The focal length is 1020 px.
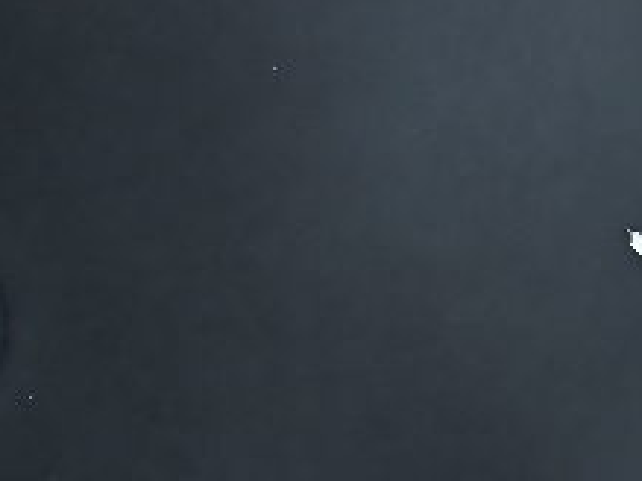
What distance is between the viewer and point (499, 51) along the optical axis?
84.4 cm

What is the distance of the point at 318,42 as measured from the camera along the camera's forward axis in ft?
2.989

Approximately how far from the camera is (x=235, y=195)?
91.6 centimetres

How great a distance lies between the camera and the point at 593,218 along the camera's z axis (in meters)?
0.792

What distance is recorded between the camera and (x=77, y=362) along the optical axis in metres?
0.946

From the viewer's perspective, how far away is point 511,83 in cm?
83.6

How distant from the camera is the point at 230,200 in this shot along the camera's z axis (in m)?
0.917

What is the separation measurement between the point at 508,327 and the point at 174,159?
33.9 cm

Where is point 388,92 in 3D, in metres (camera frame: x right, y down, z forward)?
(0.058, -0.127, 0.877)

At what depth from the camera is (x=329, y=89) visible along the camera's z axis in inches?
35.40

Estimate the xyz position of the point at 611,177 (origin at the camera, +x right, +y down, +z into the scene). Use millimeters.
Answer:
(231, -48, 792)

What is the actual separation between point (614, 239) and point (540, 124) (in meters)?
0.113

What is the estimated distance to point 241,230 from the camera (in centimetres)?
90.8

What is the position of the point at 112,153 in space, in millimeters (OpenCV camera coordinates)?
(-183, -81, 970)
